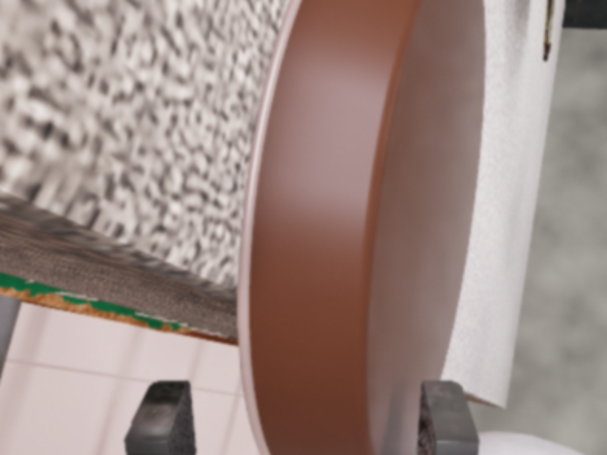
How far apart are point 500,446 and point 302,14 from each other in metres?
0.239

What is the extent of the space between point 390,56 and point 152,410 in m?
0.078

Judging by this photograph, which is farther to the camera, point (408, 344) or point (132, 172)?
point (408, 344)

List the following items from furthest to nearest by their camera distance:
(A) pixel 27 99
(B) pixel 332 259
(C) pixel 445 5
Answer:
(C) pixel 445 5 > (B) pixel 332 259 > (A) pixel 27 99

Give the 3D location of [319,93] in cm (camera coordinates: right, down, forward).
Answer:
(0.3, -2.3, 11.1)

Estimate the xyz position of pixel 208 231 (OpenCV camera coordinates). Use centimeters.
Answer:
(-1.5, 0.1, 10.0)

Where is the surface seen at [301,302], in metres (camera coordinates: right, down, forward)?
(0.000, 0.013, 0.112)

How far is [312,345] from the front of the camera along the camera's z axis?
0.115 metres

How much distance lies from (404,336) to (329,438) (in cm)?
3.2

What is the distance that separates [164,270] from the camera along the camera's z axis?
0.315ft

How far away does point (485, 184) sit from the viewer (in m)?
0.469

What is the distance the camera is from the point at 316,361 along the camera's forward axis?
0.116 meters

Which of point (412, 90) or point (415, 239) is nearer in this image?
point (412, 90)

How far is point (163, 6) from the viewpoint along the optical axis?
0.268ft

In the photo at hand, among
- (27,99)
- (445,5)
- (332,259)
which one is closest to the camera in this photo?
(27,99)

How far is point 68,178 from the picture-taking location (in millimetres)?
71

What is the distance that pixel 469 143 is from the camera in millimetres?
204

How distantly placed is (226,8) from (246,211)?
1.30 inches

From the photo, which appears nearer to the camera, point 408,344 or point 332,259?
point 332,259

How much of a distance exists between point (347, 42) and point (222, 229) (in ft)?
0.132

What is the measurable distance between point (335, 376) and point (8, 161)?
73 millimetres

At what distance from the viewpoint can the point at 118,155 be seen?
0.255ft

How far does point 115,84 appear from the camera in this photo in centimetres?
7.5
